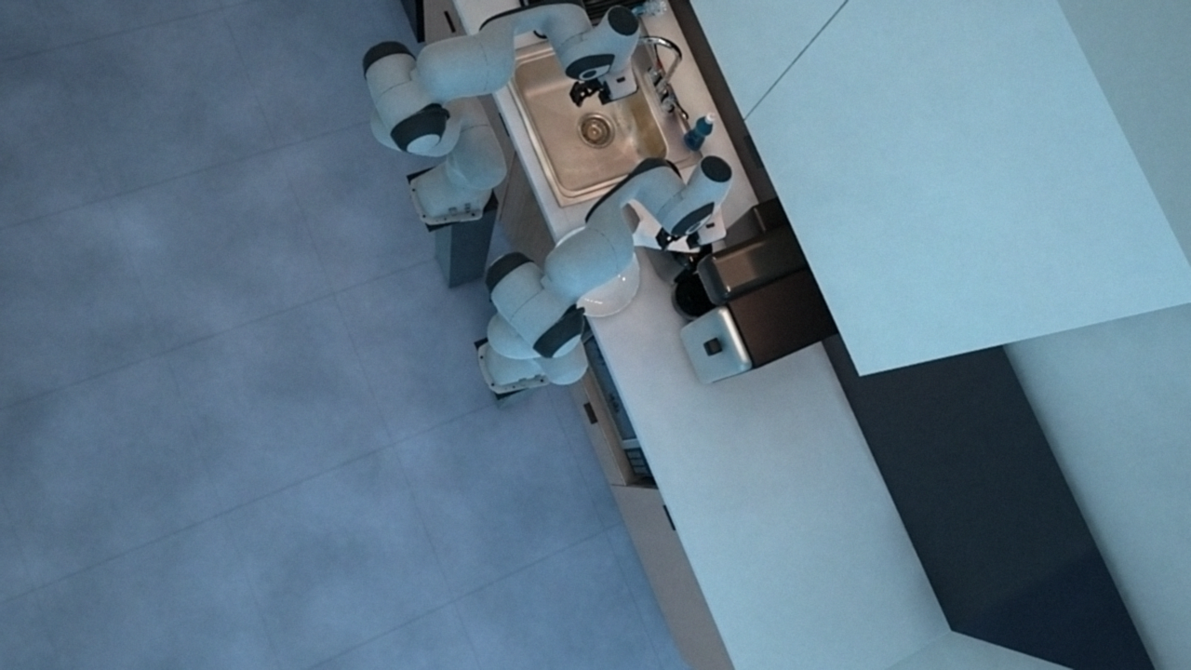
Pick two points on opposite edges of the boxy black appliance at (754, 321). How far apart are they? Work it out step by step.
Actual size ≈ 18.0 cm
Endpoints: (742, 294), (772, 361)
Size in pixels = sqrt((772 - 742)^2 + (361 - 294)^2) = 73 px
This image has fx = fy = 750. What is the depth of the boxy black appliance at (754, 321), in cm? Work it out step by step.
Distance from the camera = focal length * actual size / size in pixels = 750 * 18.0 / 73 = 184.9 cm
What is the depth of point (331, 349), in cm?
274.4
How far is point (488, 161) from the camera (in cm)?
171.3
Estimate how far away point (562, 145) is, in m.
2.28
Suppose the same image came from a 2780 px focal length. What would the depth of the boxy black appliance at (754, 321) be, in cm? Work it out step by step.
Distance from the camera = focal length * actual size / size in pixels = 2780 * 18.0 / 73 = 685.5 cm
